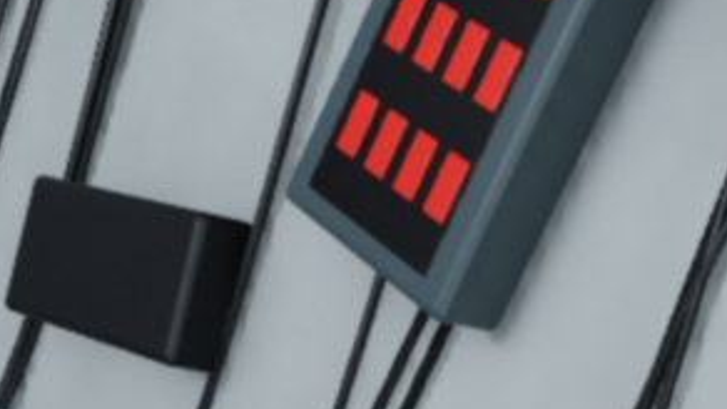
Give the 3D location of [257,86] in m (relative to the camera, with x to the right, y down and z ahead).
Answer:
(-0.042, -0.047, 0.718)

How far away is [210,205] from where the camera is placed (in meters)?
0.726

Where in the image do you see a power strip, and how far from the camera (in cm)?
[464,218], 57.2 cm

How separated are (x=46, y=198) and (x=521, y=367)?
269 millimetres

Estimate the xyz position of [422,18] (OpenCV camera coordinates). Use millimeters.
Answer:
(20, -63, 605)

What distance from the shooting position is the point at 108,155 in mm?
789

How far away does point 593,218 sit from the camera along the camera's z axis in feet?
1.874

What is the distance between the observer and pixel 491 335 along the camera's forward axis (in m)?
0.595

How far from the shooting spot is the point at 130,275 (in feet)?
2.325

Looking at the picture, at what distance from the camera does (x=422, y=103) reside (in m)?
0.597

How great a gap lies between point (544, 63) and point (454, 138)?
1.66 inches

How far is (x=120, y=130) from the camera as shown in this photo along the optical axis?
78.6 centimetres

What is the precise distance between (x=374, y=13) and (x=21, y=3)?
11.96 inches

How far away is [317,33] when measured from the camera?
68.5cm
